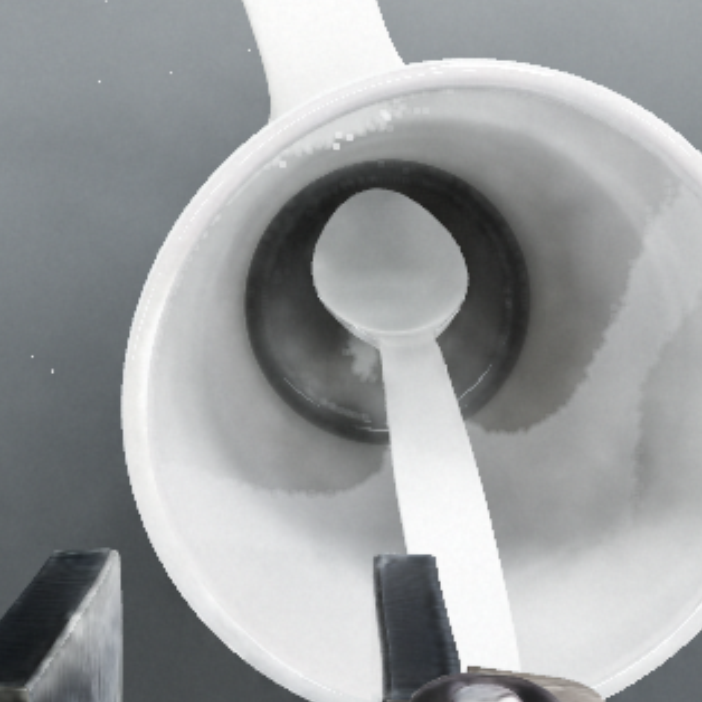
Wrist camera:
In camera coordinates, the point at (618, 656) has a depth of 15.7cm.
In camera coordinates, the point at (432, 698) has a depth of 9.0cm.
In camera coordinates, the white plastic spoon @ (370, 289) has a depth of 25.0cm.
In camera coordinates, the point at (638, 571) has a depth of 17.0cm.
